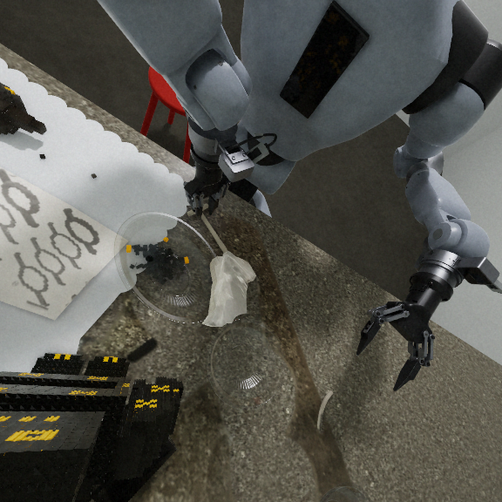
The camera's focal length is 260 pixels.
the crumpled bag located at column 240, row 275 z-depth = 55.5 cm
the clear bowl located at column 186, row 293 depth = 55.8 cm
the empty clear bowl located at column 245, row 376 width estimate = 17.0 cm
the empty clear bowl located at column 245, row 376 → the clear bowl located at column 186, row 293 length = 22.1 cm
